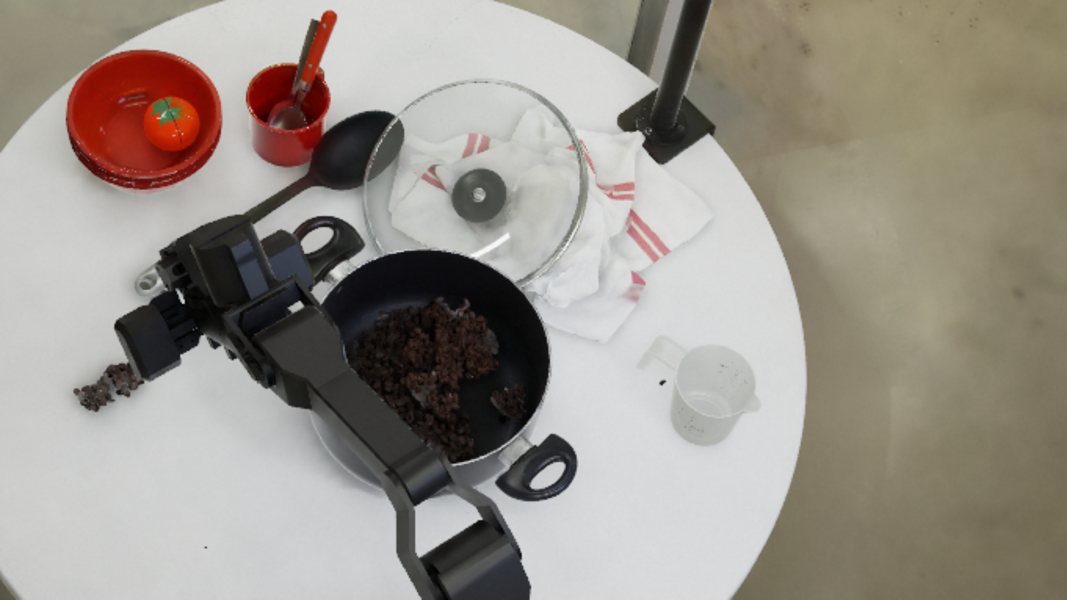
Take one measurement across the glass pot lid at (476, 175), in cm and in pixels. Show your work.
Actual span ≈ 24.5 cm
Opposite edges: (373, 151), (587, 201)
Apparent span = sqrt((587 - 373)^2 + (201 - 151)^2) = 220 px
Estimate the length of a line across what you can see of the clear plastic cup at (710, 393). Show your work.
Actual span ≈ 10.3 cm
Opposite edges: (680, 344), (733, 430)
Apparent span = sqrt((733 - 680)^2 + (430 - 344)^2) = 101 px
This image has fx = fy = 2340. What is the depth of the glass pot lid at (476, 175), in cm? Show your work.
Depth = focal length * actual span / apparent span = 2340 * 24.5 / 220 = 260.6 cm
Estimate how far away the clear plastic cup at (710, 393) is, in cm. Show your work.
Depth = focal length * actual span / apparent span = 2340 * 10.3 / 101 = 238.6 cm
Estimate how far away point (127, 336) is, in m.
2.09
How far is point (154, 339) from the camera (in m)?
2.10
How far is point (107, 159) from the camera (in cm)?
248.5
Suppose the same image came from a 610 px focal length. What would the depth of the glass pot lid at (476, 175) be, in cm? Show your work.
Depth = focal length * actual span / apparent span = 610 * 24.5 / 220 = 67.9 cm
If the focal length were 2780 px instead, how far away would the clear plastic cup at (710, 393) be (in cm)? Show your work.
Depth = focal length * actual span / apparent span = 2780 * 10.3 / 101 = 283.5 cm
